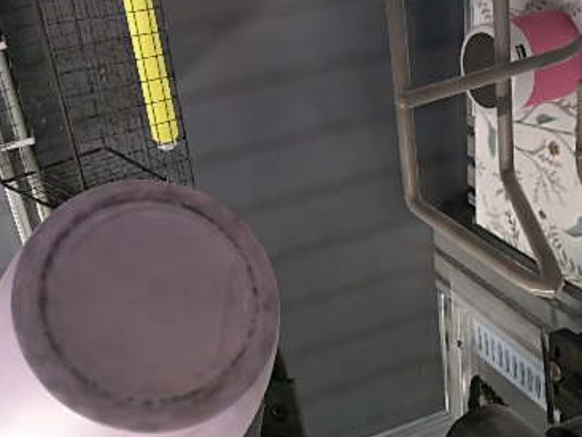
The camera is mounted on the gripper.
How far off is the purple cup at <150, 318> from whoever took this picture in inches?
5.7 inches

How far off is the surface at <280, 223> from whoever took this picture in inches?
27.6 inches

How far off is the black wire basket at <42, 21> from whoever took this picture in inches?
15.6 inches

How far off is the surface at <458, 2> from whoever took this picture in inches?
27.0 inches

